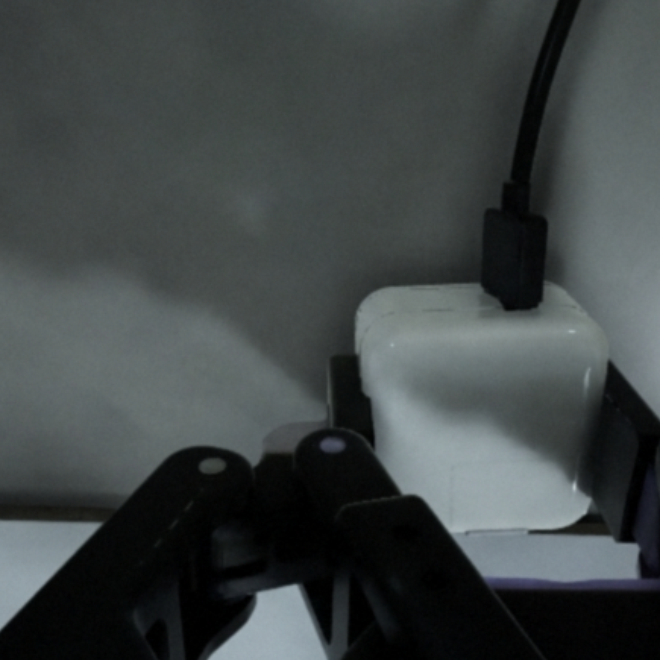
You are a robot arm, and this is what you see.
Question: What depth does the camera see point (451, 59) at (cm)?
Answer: About 15.5 cm

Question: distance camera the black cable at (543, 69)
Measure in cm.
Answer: About 13.7 cm

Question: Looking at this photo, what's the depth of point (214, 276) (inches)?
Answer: About 6.8 in

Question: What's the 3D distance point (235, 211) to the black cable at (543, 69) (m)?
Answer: About 0.067 m

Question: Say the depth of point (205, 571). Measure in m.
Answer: About 0.118 m

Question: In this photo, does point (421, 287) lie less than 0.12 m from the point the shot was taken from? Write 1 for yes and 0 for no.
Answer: 0

